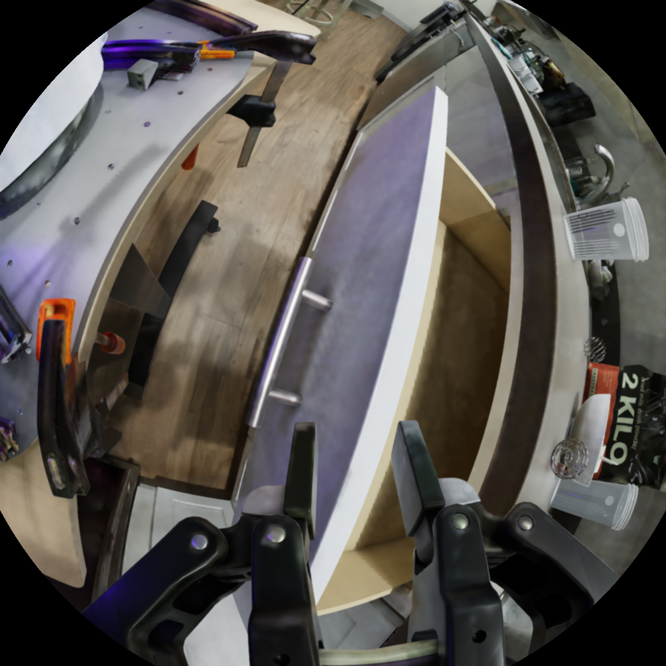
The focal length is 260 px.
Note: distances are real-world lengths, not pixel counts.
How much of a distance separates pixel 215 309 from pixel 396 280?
88.2 centimetres

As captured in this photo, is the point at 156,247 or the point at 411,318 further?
the point at 156,247

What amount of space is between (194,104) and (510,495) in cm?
40.4

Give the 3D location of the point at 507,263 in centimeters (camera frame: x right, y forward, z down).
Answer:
(30.6, 37.4, -12.3)

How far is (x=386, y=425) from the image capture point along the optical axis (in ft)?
0.426

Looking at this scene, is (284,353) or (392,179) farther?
(284,353)

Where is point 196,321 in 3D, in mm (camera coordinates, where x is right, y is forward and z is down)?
(-491, 851, -40)

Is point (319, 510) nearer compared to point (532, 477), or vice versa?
point (319, 510)

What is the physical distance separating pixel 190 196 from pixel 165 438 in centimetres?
93.1

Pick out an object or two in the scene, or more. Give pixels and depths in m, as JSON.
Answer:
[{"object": "tall clear bottle", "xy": [566, 496], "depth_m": 0.277}, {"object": "silver blending ball", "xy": [551, 460], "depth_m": 0.206}, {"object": "clear container", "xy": [600, 229], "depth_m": 0.195}]

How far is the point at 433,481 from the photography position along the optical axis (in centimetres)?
6.2

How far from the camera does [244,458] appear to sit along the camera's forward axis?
0.778m

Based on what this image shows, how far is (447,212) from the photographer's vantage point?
325 millimetres

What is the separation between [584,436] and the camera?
9.39 inches

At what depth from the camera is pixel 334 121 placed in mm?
1124

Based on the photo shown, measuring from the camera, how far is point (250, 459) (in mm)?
235

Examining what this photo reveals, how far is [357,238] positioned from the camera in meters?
0.200

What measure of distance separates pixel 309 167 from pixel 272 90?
1.015 metres
